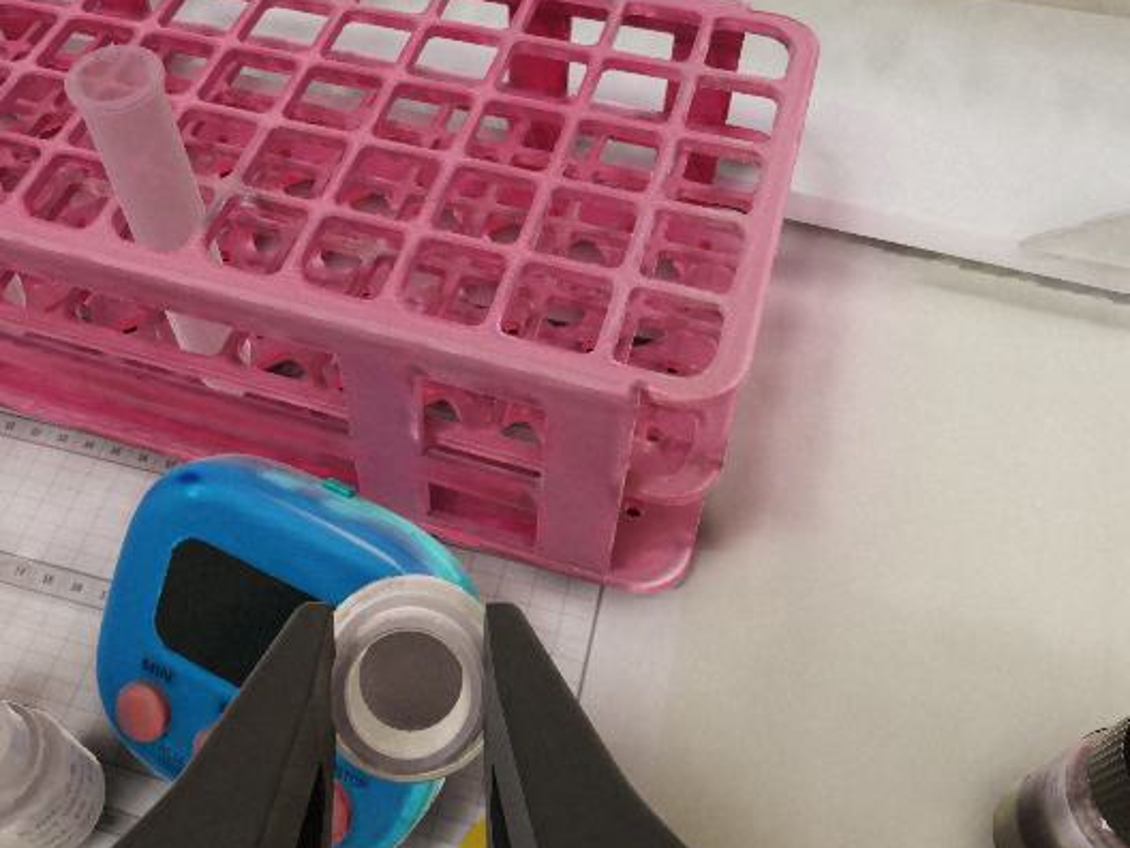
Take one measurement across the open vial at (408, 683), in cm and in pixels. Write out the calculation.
Real size: about 2.3 cm
Edges: (408, 576), (408, 783)
Size in the image = 783 - 576 = 207 px
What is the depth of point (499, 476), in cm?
21.1
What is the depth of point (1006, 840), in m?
0.190
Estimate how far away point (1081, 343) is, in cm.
26.0
